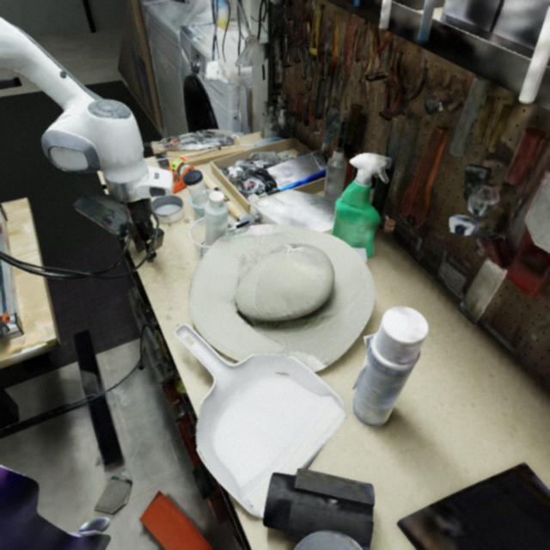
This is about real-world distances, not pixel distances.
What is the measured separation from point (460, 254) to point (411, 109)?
12.93 inches

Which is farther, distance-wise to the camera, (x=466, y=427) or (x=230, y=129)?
(x=230, y=129)

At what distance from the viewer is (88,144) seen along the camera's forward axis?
0.739m

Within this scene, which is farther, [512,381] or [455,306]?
[455,306]

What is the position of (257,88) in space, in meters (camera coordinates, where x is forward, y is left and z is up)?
(1.538, 0.065, 0.695)

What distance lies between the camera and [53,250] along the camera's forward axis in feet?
7.728

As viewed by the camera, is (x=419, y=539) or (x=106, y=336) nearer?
(x=419, y=539)

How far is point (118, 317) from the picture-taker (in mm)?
2037

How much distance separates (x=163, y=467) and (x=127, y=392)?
0.373m

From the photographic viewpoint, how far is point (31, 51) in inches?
28.83

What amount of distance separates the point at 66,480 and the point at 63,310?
33.20 inches

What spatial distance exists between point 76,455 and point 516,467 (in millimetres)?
1511

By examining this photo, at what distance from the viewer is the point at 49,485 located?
4.920 ft

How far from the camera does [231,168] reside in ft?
3.943

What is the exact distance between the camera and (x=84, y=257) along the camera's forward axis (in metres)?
2.325

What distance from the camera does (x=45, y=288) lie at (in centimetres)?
109.1

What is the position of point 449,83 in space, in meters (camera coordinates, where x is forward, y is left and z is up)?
(0.775, -0.328, 0.358)
